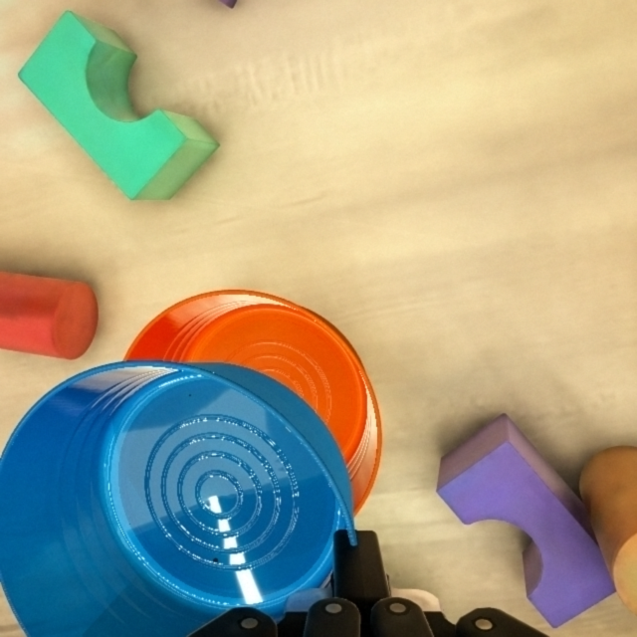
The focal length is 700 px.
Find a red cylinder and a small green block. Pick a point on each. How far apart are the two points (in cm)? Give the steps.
Red cylinder: at (49, 312), depth ≈ 32.0 cm
Small green block: at (107, 125), depth ≈ 29.6 cm
Difference in the image plane ≈ 8.6 cm
Depth difference = 32.0 - 29.6 = 2.4 cm
Total distance = √(difference in the image plane² + depth difference²) = √(8.6² + 2.4²) = 8.9 cm
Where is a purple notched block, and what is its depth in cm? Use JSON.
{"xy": [568, 561], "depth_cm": 28.4}
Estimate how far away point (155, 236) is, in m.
0.341
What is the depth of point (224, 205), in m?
0.331
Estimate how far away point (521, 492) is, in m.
0.283
